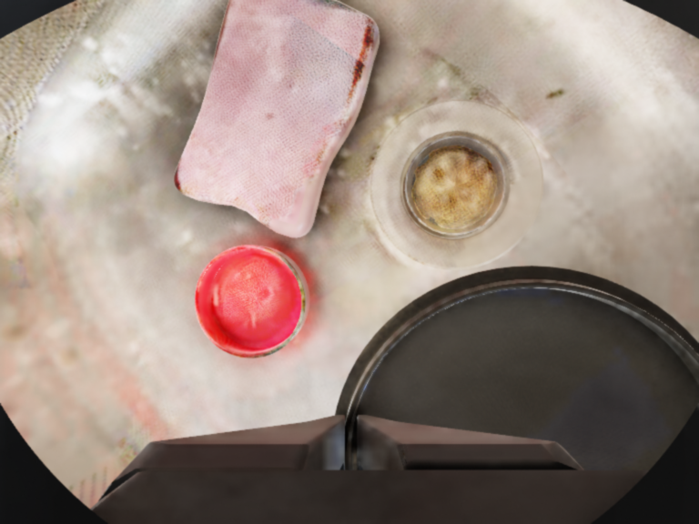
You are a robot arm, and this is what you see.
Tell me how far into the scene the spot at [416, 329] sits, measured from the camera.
Roughly 4.6in.
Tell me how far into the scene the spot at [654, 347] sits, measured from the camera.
Roughly 4.4in.
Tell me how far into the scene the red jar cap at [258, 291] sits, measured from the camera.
Roughly 9.0in.
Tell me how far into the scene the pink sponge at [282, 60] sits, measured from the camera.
Roughly 7.9in.
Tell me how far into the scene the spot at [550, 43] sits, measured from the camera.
Roughly 8.0in.
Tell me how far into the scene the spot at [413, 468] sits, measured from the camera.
Roughly 1.7in.
